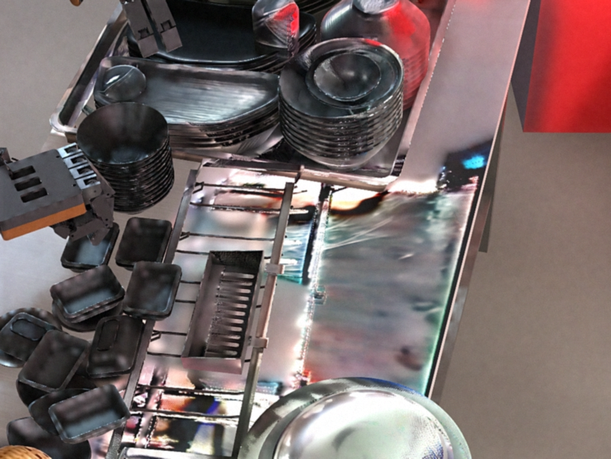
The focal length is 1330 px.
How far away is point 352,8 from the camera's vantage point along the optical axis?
2138 millimetres

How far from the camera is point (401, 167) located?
2064 millimetres

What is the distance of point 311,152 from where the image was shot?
79.97 inches

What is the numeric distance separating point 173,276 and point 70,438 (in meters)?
0.314

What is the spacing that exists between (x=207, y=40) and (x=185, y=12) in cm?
7.8

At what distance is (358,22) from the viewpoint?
83.62 inches

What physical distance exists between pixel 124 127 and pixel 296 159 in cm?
28.7

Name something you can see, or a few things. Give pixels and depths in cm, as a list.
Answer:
- slotted rectangular holder (224, 282): 194.3 cm
- black rectangular dish (97, 408): 173.9 cm
- metal dish rack (251, 377): 178.8 cm

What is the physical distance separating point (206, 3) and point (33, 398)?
785mm

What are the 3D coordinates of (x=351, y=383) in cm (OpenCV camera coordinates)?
(5.9, 19.7, 171.2)

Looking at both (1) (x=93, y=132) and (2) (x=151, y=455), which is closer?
(2) (x=151, y=455)

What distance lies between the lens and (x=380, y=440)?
1616 millimetres

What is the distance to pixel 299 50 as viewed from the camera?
220.3cm

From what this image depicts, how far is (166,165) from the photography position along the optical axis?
198.5 centimetres

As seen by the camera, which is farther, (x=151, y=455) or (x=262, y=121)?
(x=262, y=121)

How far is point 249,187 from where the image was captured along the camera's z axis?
6.852 feet

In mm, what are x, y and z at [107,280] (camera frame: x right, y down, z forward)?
(-287, 73, 1929)

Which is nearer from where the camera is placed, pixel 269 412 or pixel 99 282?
pixel 269 412
